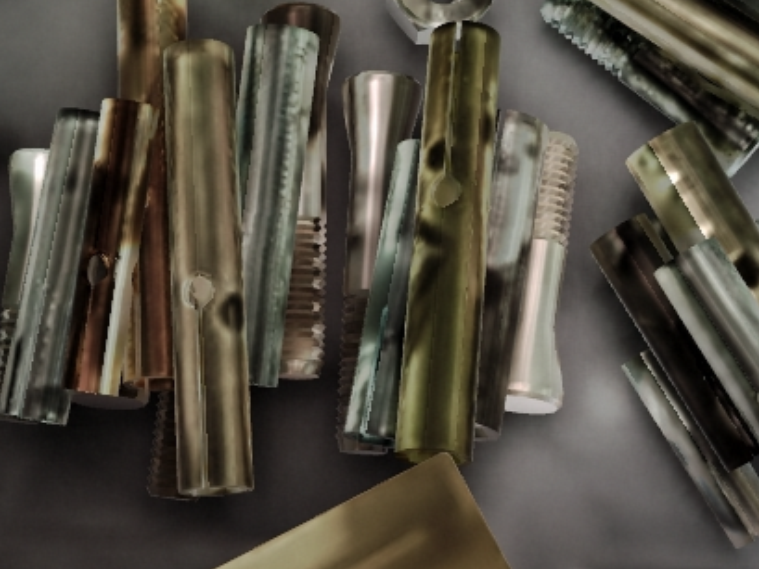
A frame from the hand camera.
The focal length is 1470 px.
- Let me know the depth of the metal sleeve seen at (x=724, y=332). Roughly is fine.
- The depth is 0.19 m.
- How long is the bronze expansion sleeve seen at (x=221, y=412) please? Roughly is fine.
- It comes to about 0.06 m.
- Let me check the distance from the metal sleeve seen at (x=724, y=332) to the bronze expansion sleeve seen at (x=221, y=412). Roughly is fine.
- Around 0.06 m.
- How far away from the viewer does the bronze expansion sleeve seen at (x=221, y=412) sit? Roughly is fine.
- Roughly 0.18 m.
